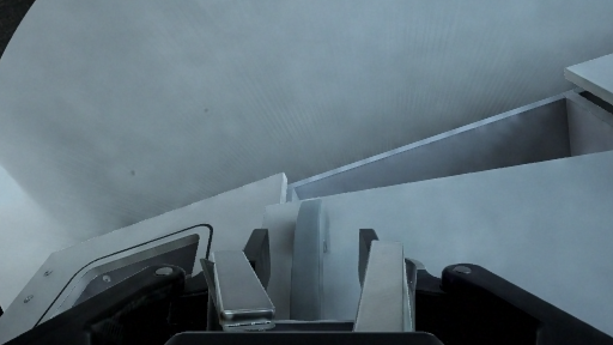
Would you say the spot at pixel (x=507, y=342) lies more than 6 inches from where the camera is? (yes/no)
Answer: no
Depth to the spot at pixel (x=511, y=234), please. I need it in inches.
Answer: around 8.0 inches
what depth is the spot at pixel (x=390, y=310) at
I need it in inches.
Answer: around 3.5 inches
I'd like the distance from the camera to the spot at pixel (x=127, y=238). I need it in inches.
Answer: around 15.4 inches
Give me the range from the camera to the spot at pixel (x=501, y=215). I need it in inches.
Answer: around 8.5 inches
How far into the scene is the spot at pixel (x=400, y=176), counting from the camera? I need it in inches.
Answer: around 14.7 inches
